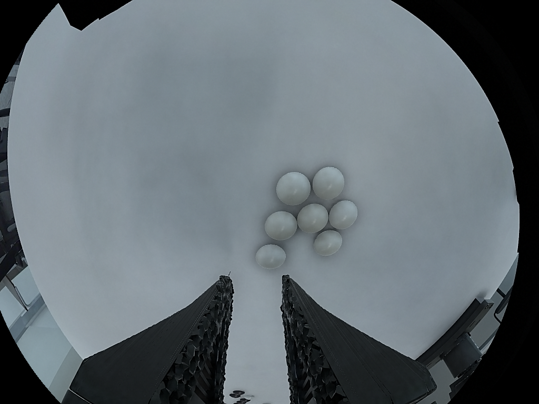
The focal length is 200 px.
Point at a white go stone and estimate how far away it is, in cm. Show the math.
Pixel: (270, 259)
Endpoints: (255, 256), (285, 256)
Span in the image = 285 - 255 = 30 px
Physical span ~ 1.7 cm
Distance = focal length * physical span / span in the image = 200 * 1.7 / 30 = 11.3 cm
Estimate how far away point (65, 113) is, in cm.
7.5
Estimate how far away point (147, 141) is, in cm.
8.9
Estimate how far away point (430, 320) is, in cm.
16.4
